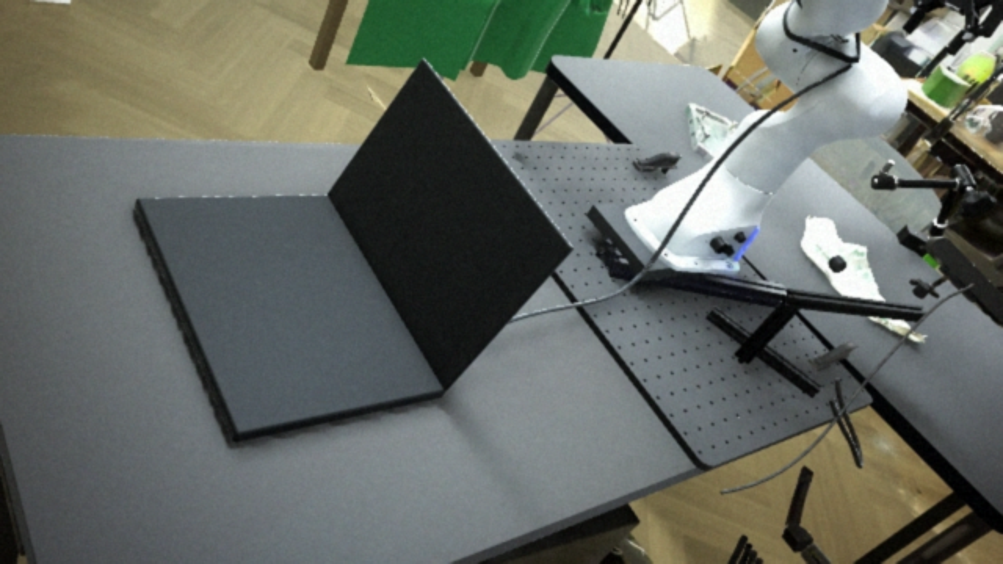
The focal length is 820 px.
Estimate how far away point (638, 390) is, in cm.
110.9
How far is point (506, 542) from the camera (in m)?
0.84
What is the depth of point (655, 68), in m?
2.11
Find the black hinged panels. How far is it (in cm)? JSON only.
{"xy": [383, 281], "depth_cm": 100.9}
